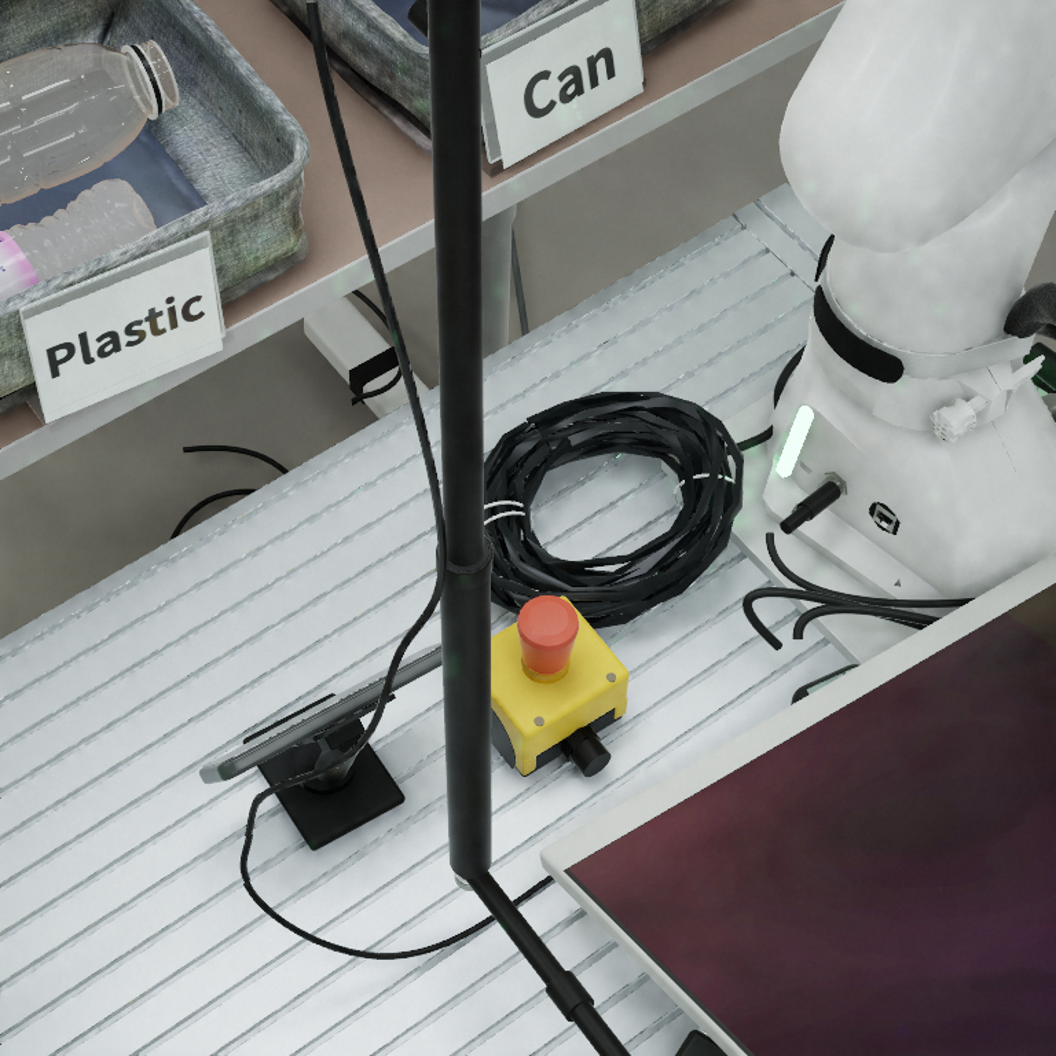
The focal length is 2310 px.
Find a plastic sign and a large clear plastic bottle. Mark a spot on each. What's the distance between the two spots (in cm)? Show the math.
Plastic sign: pixel (127, 333), depth ≈ 126.9 cm
Large clear plastic bottle: pixel (41, 143), depth ≈ 132.2 cm
Gap in the image plane ≈ 12.7 cm
Depth gap = 132.2 - 126.9 = 5.3 cm
Distance = √(gap in the image plane² + depth gap²) = √(12.7² + 5.3²) = 13.8 cm
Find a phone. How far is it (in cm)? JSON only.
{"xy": [249, 750], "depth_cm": 120.4}
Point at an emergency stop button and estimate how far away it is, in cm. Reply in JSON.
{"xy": [543, 649], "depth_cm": 126.8}
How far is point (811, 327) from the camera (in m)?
1.358
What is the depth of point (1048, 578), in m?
1.348
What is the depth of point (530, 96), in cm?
138.4
